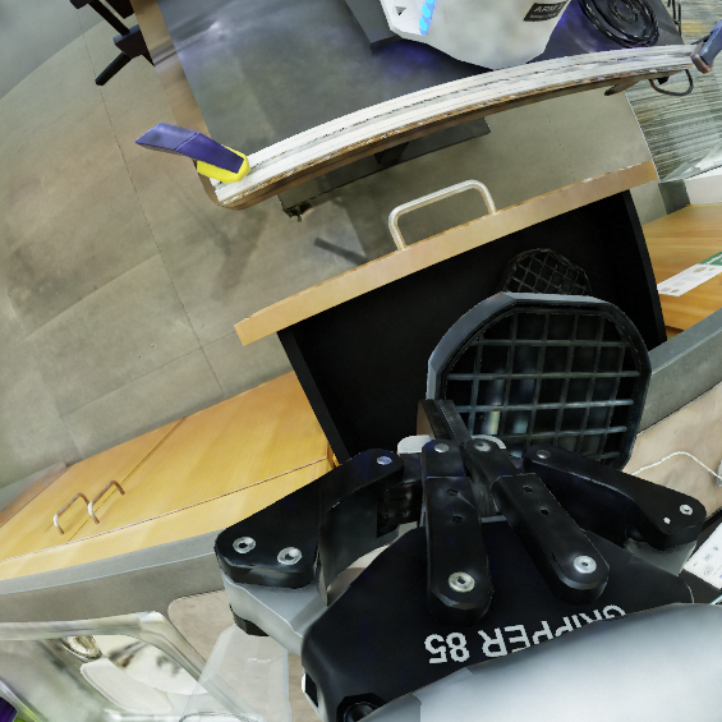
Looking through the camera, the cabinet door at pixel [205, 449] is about 27.3 in away.
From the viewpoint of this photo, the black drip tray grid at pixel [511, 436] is 6.8 in away.
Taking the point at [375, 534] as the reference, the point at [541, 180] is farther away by 37.8 in.
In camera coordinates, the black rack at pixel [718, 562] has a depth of 11.2 in.
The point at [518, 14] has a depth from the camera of 8.8 in.
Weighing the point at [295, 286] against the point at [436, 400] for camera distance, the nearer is the point at [436, 400].
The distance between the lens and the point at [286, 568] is 3.0 in.
